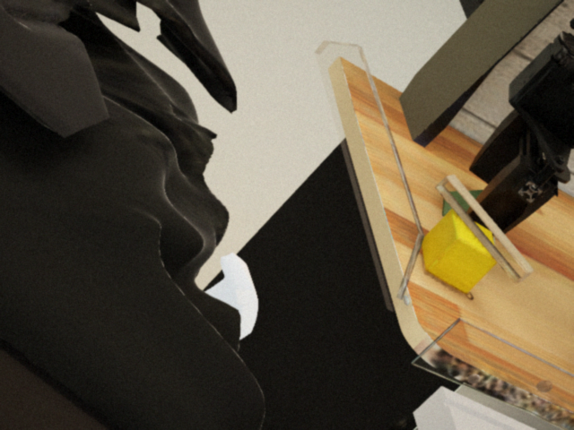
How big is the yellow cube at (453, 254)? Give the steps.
Actual size ≈ 3.8 cm
Endpoints: (430, 231), (479, 280)
Apparent size = sqrt((479 - 430)^2 + (280 - 231)^2) = 69 px
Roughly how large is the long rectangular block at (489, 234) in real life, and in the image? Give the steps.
Actual size ≈ 7.4 cm
Endpoints: (443, 179), (525, 278)
Apparent size = sqrt((525 - 443)^2 + (278 - 179)^2) = 129 px
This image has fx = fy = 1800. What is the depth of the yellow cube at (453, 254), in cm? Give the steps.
Depth = focal length * actual size / apparent size = 1800 * 3.8 / 69 = 99.1 cm
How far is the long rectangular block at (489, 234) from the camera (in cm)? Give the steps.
Depth = focal length * actual size / apparent size = 1800 * 7.4 / 129 = 103.3 cm
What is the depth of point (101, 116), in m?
0.830
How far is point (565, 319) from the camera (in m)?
1.055
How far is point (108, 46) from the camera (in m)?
0.942
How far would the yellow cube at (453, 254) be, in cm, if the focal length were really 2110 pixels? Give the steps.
Depth = focal length * actual size / apparent size = 2110 * 3.8 / 69 = 116.2 cm
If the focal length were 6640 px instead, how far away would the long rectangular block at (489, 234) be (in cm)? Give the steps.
Depth = focal length * actual size / apparent size = 6640 * 7.4 / 129 = 380.9 cm
